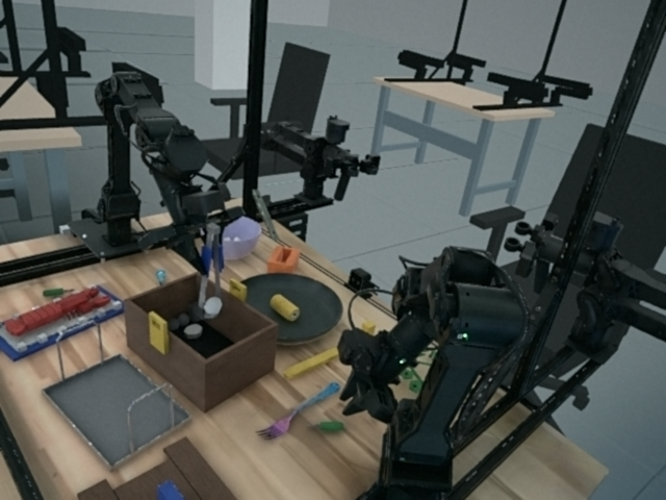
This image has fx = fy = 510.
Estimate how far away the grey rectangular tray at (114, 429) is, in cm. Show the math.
Actual span ≈ 15.0 cm
Edge pixels: (70, 427), (137, 367)
Span in pixels = √((137 - 70)² + (427 - 367)²) = 90 px
Distance from the camera = focal length × actual span / span in pixels = 510 × 15.0 / 90 = 85.0 cm
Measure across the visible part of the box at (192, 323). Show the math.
Actual span ≈ 25.5 cm
Edge pixels: (160, 285), (246, 386)
Span in pixels = √((246 - 160)² + (386 - 285)²) = 133 px
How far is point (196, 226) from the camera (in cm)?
86.6
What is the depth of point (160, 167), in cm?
81.6
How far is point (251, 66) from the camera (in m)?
1.277
